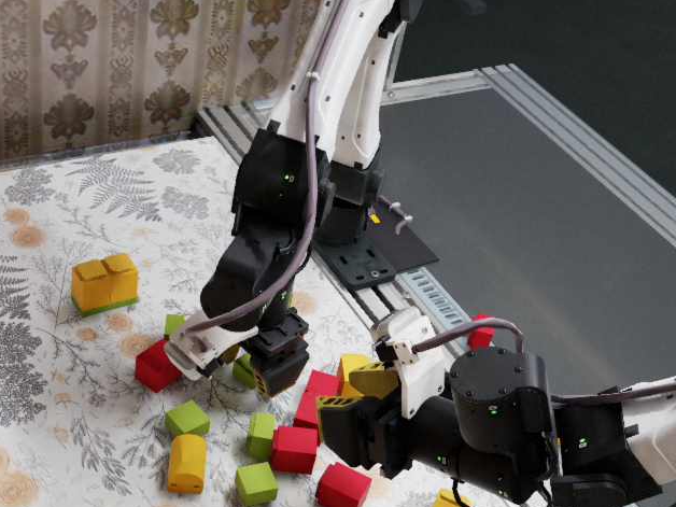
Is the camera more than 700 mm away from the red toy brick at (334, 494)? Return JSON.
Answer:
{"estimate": true}
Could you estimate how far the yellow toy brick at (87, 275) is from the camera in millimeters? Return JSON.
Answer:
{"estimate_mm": 1110}
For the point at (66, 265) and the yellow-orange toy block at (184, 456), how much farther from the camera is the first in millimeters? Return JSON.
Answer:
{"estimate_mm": 222}
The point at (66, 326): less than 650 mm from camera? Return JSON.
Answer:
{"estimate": false}
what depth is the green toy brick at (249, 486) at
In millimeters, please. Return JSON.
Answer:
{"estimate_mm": 971}
